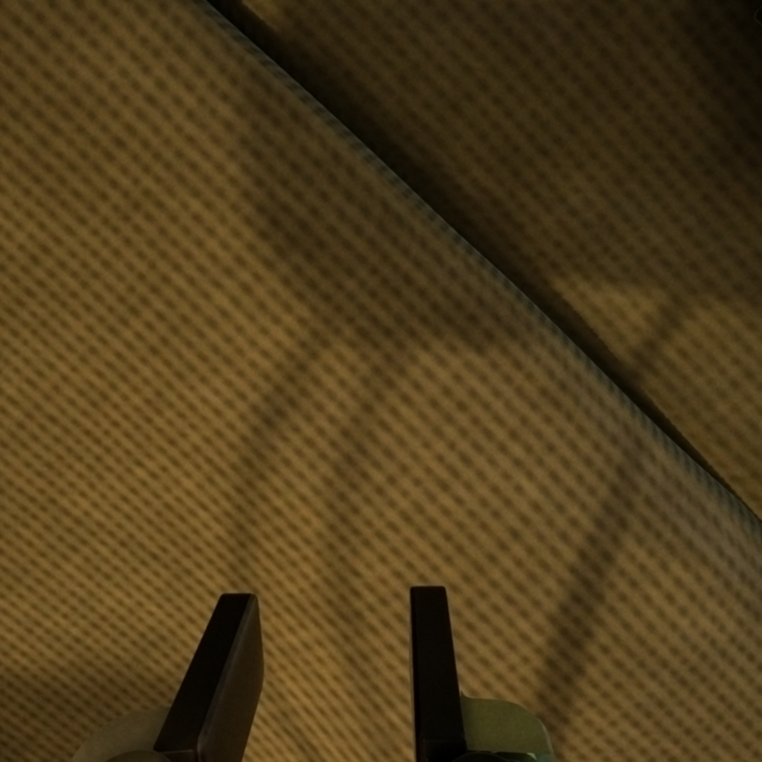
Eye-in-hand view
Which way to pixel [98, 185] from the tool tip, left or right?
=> Left
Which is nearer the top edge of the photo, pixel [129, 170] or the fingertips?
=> Pixel [129, 170]
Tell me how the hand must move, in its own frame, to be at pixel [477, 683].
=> 4.3 cm to the right; 7.6 cm down; 7.2 cm forward
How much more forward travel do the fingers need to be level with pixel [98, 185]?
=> Around 9.9 cm
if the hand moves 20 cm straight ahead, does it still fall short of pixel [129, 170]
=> No
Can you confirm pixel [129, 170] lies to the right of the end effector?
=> No
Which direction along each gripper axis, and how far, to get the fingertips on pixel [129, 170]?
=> 7.1 cm to the left; 9.5 cm up; 9.9 cm forward
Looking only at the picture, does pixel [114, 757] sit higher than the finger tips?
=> No
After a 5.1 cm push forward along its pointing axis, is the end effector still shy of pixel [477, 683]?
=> Yes
